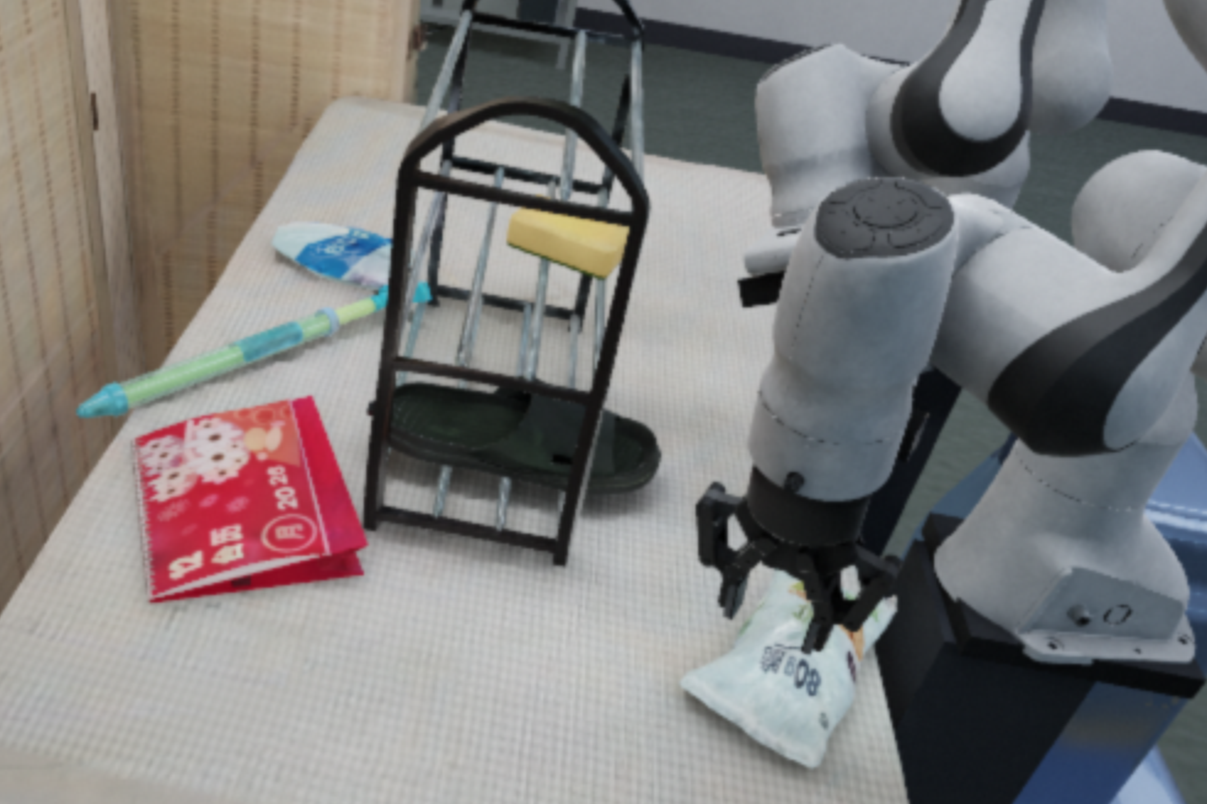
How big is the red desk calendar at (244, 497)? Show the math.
True size ≈ 18.1 cm
Opposite edges: (137, 512), (346, 484)
Size in the image = √((346 − 137)² + (512 − 484)²) = 211 px
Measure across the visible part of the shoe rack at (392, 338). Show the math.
True size ≈ 18.3 cm
Opposite edges: (393, 226), (636, 271)
Size in the image = √((636 − 393)² + (271 − 226)²) = 247 px
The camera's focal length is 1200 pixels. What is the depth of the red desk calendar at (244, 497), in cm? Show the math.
Distance = focal length × true size ÷ size in the image = 1200 × 18.1 ÷ 211 = 102.9 cm
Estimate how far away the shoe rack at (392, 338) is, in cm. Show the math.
Distance = focal length × true size ÷ size in the image = 1200 × 18.3 ÷ 247 = 88.9 cm
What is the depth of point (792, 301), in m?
0.662
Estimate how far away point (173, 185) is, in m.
1.985
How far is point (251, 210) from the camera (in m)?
2.013
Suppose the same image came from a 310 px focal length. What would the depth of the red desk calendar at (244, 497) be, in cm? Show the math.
Distance = focal length × true size ÷ size in the image = 310 × 18.1 ÷ 211 = 26.6 cm
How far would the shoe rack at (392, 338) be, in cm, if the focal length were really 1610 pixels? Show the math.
Distance = focal length × true size ÷ size in the image = 1610 × 18.3 ÷ 247 = 119.3 cm
